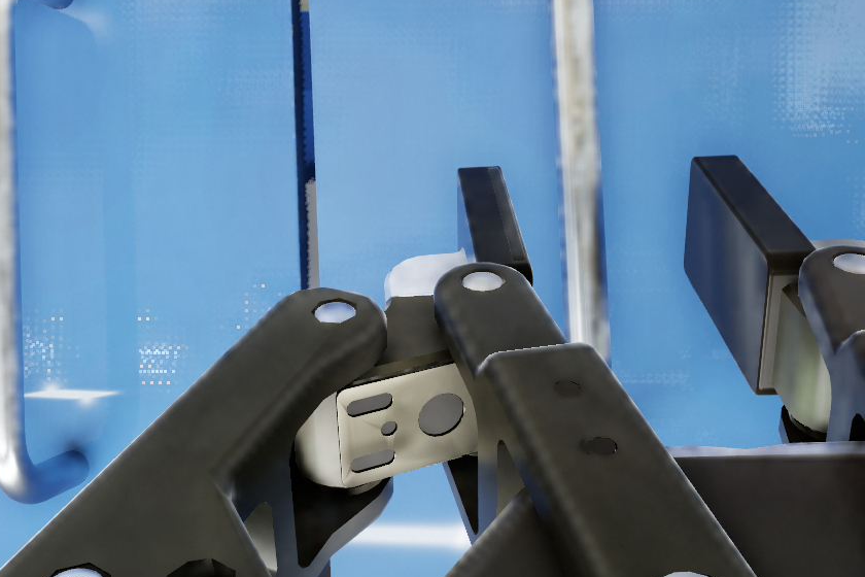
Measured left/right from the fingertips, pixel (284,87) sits 5.4 cm left.
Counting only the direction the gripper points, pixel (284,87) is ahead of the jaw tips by 4.8 cm.
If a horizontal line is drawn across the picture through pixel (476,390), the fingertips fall above it.
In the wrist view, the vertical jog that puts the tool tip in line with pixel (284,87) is 0.6 cm up.
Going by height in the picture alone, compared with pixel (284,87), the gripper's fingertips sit lower.
